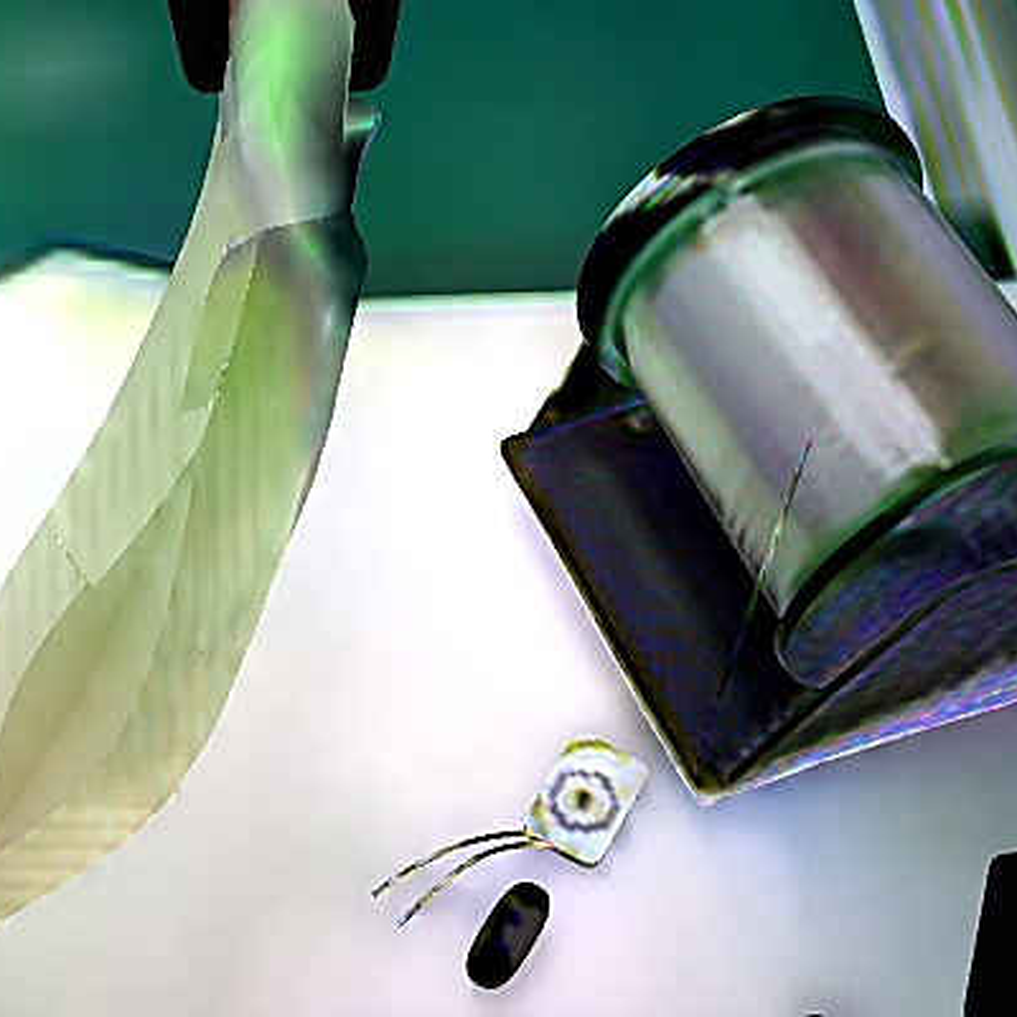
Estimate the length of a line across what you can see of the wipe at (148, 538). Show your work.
Actual size ≈ 1.8 cm
Edges: (55, 499), (269, 589)
Size in the image = √((269 - 55)² + (589 - 499)²) = 232 px
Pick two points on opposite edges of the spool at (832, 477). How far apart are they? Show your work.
Actual size ≈ 11.5 cm
Edges: (659, 165), (965, 716)
Size in the image = √((965 - 659)² + (716 - 165)²) = 630 px
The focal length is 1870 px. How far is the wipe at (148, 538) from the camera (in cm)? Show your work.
Distance from the camera = focal length · actual size / size in the image = 1870 · 1.8 / 232 = 14.5 cm
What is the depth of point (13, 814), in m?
0.15
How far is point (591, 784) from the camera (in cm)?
33.7
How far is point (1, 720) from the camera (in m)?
0.15
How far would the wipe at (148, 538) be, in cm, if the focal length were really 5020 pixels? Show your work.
Distance from the camera = focal length · actual size / size in the image = 5020 · 1.8 / 232 = 38.9 cm
